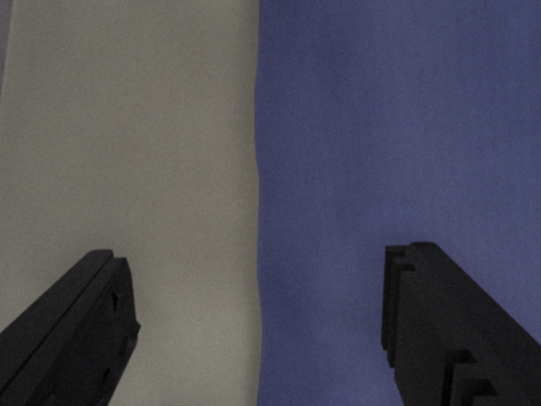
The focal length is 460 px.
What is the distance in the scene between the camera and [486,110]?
62 millimetres

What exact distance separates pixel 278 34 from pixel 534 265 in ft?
0.16

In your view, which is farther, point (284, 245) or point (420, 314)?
point (284, 245)

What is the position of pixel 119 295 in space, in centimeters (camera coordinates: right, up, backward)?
(-2.0, -1.2, -6.1)

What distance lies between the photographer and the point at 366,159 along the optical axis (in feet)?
0.21

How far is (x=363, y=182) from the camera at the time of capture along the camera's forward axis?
6.5 centimetres

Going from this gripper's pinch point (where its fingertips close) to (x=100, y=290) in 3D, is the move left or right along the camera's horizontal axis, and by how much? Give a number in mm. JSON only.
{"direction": "left", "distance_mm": 20}

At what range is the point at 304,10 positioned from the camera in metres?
0.06

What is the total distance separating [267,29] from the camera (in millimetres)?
63

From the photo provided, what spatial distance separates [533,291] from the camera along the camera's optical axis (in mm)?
69

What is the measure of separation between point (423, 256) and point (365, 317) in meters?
0.01

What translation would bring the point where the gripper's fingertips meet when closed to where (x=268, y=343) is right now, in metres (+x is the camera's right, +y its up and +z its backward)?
(0.001, -0.010, -0.010)

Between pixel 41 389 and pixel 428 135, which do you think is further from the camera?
pixel 428 135

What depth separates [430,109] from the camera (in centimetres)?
6.2

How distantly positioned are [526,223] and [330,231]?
0.03 meters

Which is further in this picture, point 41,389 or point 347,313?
point 347,313

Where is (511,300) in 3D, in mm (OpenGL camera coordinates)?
(36, -15, -69)

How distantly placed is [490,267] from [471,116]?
0.02 meters

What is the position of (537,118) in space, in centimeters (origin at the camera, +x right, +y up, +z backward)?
(3.6, 1.1, -6.2)

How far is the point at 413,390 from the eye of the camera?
0.05m

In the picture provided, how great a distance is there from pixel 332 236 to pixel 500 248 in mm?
24

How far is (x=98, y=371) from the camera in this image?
5.4cm

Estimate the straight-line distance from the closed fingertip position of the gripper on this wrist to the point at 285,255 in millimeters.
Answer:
7

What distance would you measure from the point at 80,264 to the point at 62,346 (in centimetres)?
1.8
